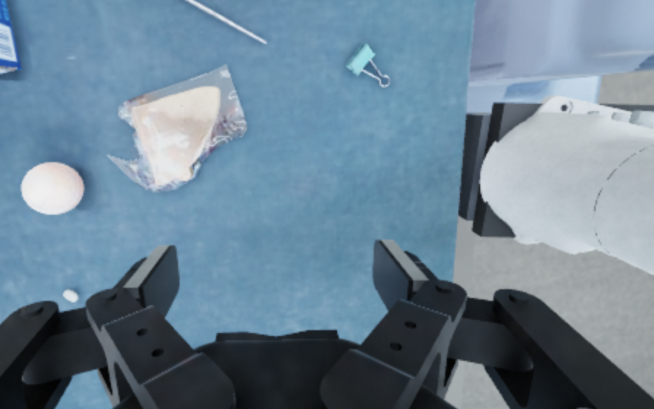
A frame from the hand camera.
<question>Is distance camera to the point at (155, 232) smaller than 60 centimetres?</question>
<answer>Yep.</answer>
<question>Tell me if the tan package located at (190, 105) is nearer to the camera than 60 centimetres.</question>
<answer>Yep.</answer>
<question>Find the depth of the point at (435, 3). Round it. Write numbers in words.</question>
<answer>Forty-one centimetres.</answer>
<question>What's the distance from my viewpoint to the pale ball located at (60, 192)? Round it. Write numbers in words.</question>
<answer>Thirty-four centimetres.</answer>
<question>depth of the teal binder clip located at (362, 60)
Round it. Write numbers in words.</question>
<answer>Forty centimetres.</answer>
<question>Need the farther of the point at (222, 225) and the point at (651, 167) from the camera.</question>
<answer>The point at (222, 225).</answer>
